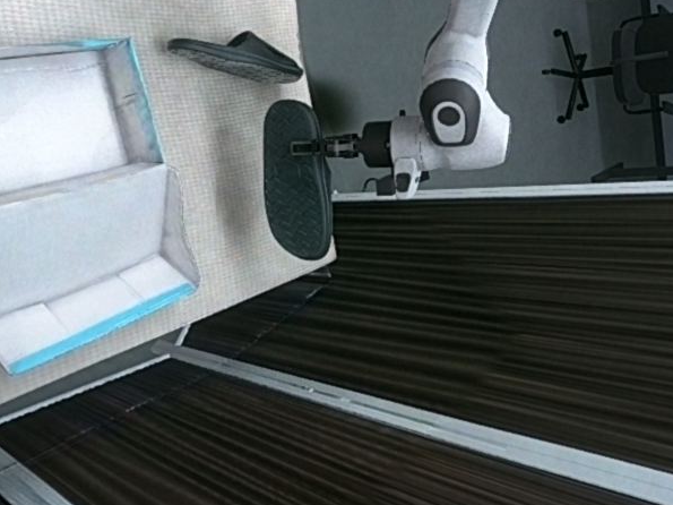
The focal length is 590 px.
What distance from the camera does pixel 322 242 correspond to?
0.992 metres

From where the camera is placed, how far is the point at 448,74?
774 millimetres

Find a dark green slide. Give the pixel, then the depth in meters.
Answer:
[303,211], 0.987 meters

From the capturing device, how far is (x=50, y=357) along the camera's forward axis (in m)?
0.840

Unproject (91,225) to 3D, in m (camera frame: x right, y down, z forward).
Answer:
(-0.357, -0.045, 0.888)

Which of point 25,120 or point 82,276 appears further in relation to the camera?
point 82,276

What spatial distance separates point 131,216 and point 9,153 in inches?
7.34

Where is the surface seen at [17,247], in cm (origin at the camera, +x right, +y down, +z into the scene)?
(-42.4, -1.3, 82.2)

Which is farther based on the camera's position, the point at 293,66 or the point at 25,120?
the point at 293,66

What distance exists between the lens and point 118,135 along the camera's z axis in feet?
3.172

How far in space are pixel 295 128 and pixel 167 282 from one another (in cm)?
32.5

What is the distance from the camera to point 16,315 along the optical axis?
87.4 cm

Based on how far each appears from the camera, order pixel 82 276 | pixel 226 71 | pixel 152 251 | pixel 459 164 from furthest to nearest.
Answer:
pixel 226 71, pixel 152 251, pixel 82 276, pixel 459 164

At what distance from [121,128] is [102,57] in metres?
0.117

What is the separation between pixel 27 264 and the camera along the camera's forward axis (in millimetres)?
850

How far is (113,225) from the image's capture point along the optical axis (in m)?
0.920

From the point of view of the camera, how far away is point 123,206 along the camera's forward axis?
91.0 cm

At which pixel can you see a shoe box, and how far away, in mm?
[52, 228], 842 mm

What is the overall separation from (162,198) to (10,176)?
20.9 cm
